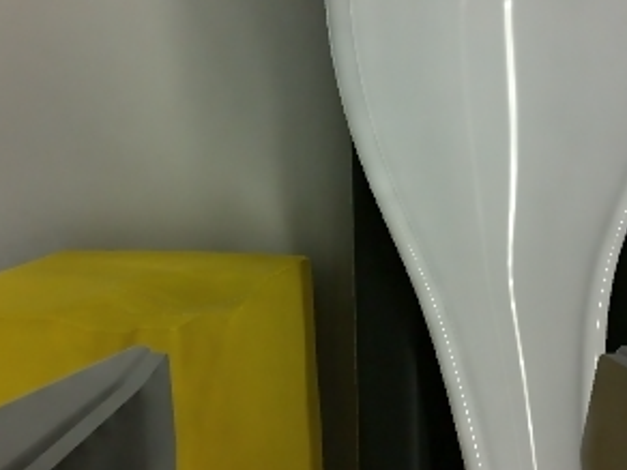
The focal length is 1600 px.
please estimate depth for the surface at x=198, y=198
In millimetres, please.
187 mm.

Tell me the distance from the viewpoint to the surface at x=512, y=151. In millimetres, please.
163 mm.

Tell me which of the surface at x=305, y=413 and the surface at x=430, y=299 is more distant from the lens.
The surface at x=305, y=413.

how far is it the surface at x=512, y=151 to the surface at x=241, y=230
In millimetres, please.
37 mm.

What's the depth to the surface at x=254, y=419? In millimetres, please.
168 mm.

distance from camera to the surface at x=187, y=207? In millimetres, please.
188 mm.

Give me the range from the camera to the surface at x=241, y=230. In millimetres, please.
186 mm.

